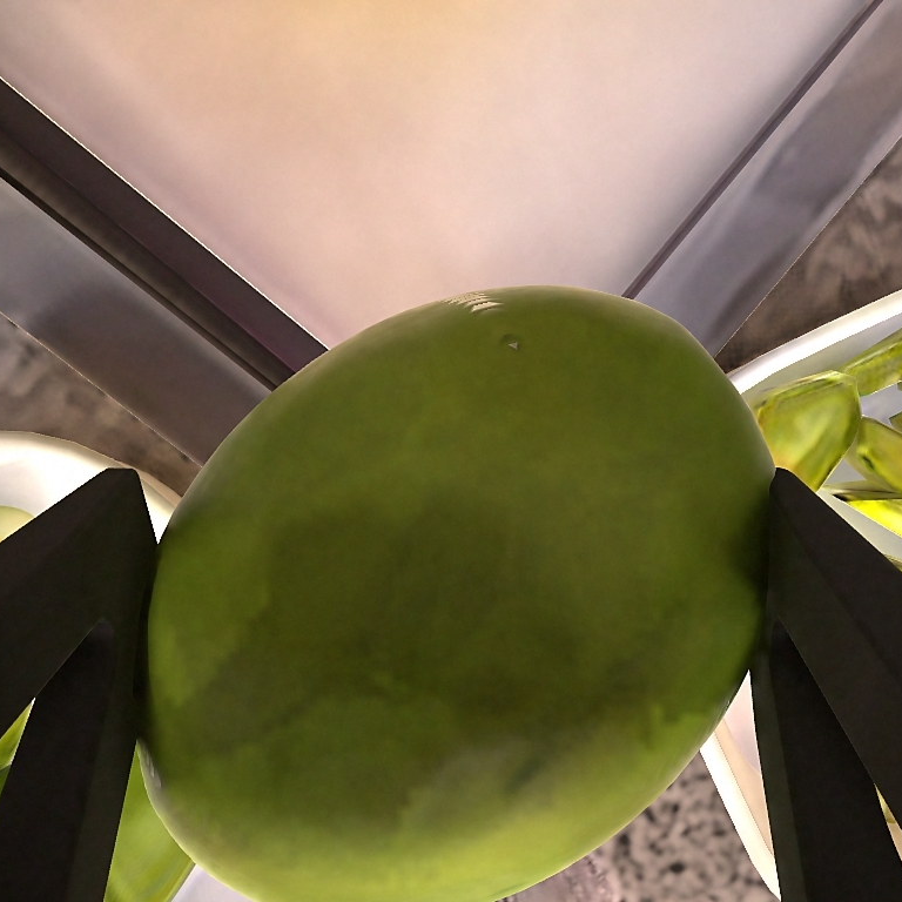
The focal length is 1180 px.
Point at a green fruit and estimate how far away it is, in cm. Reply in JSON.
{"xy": [449, 543], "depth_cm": 9.4}
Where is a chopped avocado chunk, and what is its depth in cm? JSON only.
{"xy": [868, 497], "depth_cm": 25.4}
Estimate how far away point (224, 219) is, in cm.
26.8
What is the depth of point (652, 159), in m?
0.268
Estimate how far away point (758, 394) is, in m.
0.263
